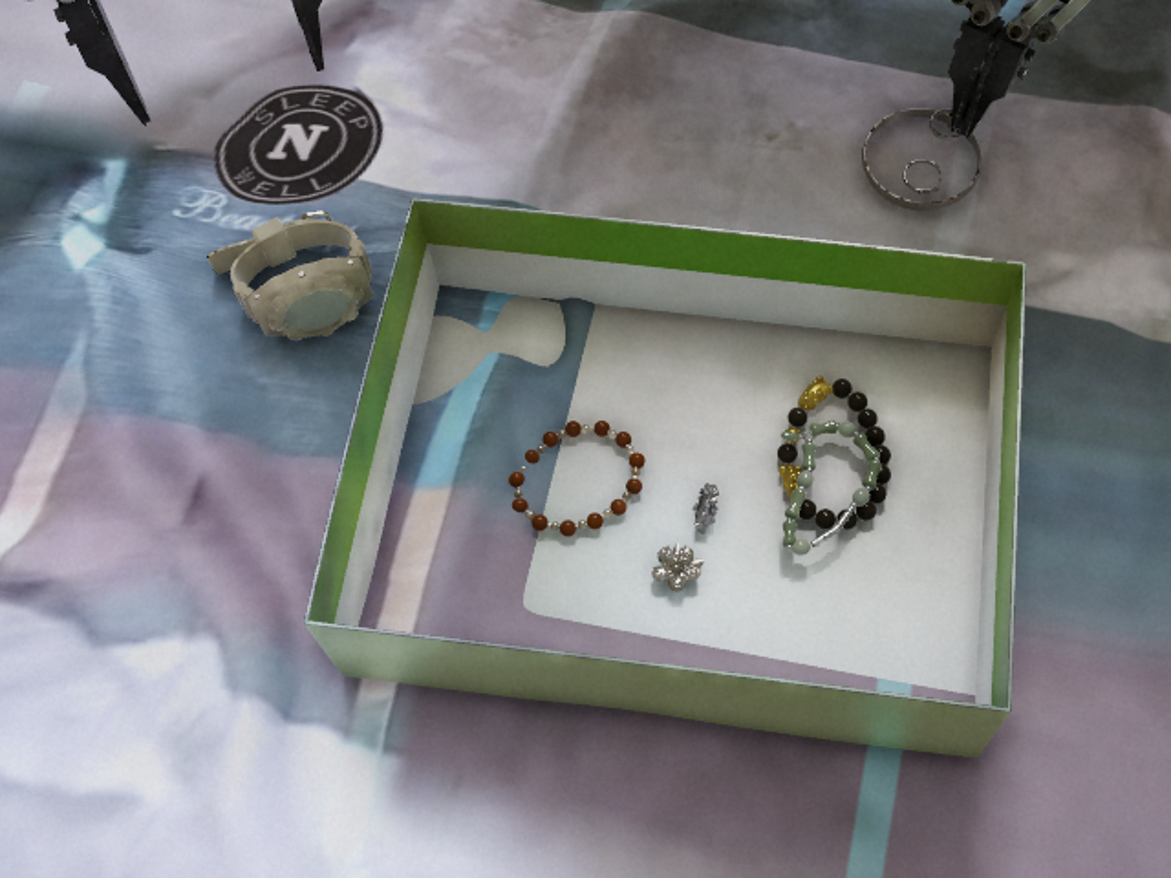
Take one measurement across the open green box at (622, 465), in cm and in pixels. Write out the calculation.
Actual size ≈ 28.6 cm
Edge pixels: (347, 433), (1017, 512)
Size in the image = √((1017 − 347)² + (512 − 433)²) = 675 px
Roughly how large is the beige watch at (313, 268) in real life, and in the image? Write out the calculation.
Actual size ≈ 6.3 cm
Edge pixels: (243, 309), (362, 241)
Size in the image = √((362 − 243)² + (309 − 241)²) = 137 px
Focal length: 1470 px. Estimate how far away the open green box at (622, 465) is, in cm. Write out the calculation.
Distance from the camera = focal length × actual size / size in the image = 1470 × 28.6 / 675 = 62.3 cm
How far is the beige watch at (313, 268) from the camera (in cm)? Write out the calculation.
Distance from the camera = focal length × actual size / size in the image = 1470 × 6.3 / 137 = 67.6 cm
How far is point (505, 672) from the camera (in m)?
0.589
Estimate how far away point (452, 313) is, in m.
0.708
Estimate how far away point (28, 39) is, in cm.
78.5
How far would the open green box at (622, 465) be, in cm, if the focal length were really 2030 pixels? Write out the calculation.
Distance from the camera = focal length × actual size / size in the image = 2030 × 28.6 / 675 = 86.0 cm
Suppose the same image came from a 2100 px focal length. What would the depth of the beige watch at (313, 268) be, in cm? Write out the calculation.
Distance from the camera = focal length × actual size / size in the image = 2100 × 6.3 / 137 = 96.6 cm
